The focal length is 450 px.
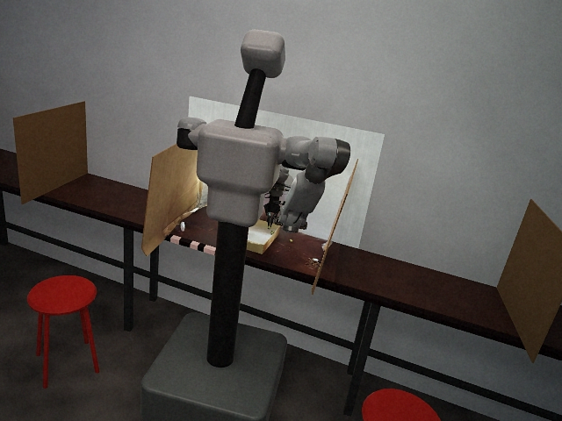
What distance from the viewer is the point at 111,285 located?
9.714ft

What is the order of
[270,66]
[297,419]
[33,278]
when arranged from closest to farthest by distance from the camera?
[270,66], [297,419], [33,278]

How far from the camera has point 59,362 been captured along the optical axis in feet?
7.47

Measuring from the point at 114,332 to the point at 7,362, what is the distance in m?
0.54

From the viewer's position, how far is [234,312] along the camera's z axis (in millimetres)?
1961

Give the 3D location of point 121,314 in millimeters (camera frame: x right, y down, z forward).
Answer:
(-978, 637, 2703)

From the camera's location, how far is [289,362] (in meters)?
2.53

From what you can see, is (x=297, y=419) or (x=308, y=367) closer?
(x=297, y=419)

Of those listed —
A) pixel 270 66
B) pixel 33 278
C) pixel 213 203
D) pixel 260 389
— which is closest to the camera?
pixel 270 66

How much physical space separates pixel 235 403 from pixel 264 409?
12.5 cm

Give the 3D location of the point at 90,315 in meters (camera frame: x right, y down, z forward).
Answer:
(-1.149, 0.633, 2.654)

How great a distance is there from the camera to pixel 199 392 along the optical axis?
1.91 m

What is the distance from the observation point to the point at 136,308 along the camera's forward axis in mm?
2779

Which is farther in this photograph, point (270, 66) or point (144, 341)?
point (144, 341)

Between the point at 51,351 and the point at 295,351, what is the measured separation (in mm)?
1345

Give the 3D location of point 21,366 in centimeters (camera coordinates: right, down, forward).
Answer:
(-132.0, 79.2, 222.0)

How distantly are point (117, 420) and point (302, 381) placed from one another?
95.3 cm

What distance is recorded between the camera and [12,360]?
224.2 centimetres

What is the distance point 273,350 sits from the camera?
2.22m

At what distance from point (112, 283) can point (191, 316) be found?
0.90 metres

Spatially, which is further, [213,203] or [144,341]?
[144,341]

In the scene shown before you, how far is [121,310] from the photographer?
2.73 m

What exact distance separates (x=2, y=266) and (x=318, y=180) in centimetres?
260.9
